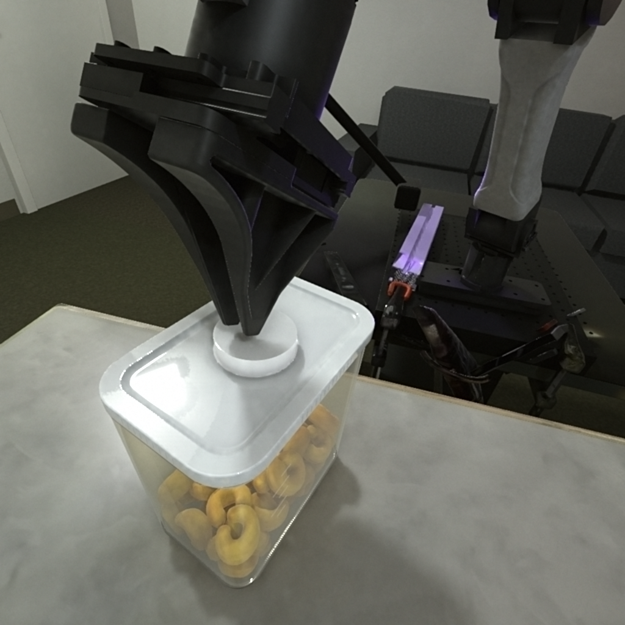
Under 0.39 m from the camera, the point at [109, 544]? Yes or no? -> yes
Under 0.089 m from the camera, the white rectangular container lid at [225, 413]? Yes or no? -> no
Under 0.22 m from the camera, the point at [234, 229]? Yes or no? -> yes
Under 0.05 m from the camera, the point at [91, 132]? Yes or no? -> no
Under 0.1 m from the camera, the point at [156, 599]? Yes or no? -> no
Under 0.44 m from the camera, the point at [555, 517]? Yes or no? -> yes
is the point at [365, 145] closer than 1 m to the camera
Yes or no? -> yes
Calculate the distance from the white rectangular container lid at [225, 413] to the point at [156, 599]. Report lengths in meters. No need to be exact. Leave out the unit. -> 0.17
